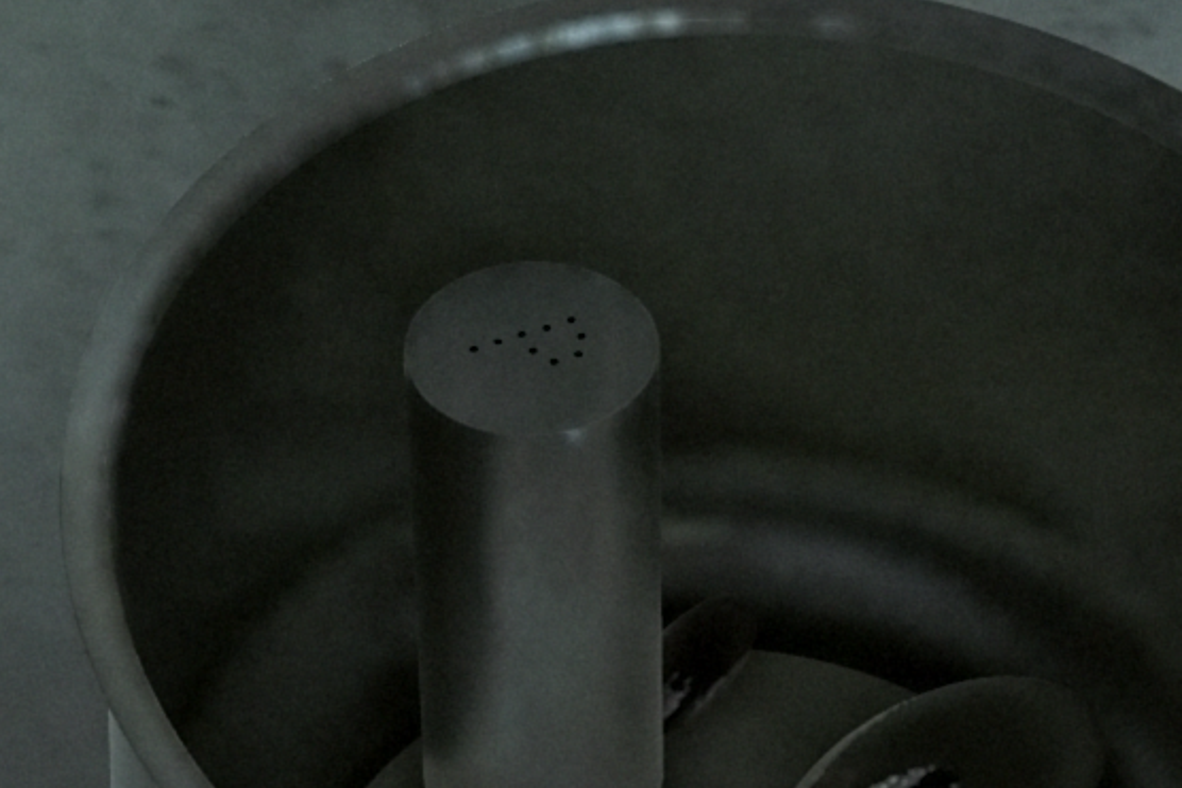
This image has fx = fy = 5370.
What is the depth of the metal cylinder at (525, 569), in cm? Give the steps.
Actual span ~ 3.2 cm
Edge pixels: (414, 572), (660, 566)
Apparent span = sqrt((660 - 414)**2 + (572 - 566)**2) = 246 px
Depth = focal length * actual span / apparent span = 5370 * 3.2 / 246 = 69.9 cm
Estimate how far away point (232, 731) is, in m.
0.72
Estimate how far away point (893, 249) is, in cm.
72.0
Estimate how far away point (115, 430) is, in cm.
63.7
